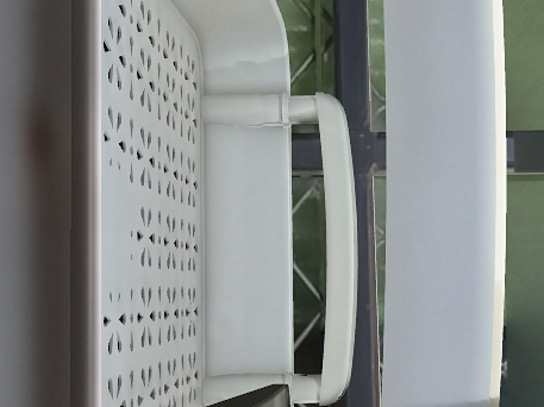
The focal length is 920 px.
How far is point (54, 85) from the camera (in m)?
0.200
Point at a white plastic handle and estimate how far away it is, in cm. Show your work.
Location: (433, 191)
Endpoints: (385, 237), (505, 238)
Size in the image = √((505 - 385)² + (238 - 237)²) = 120 px
Actual size ≈ 1.8 cm
Depth = focal length × actual size / size in the image = 920 × 1.8 / 120 = 13.8 cm
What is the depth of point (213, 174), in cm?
56.0
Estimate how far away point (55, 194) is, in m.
0.198
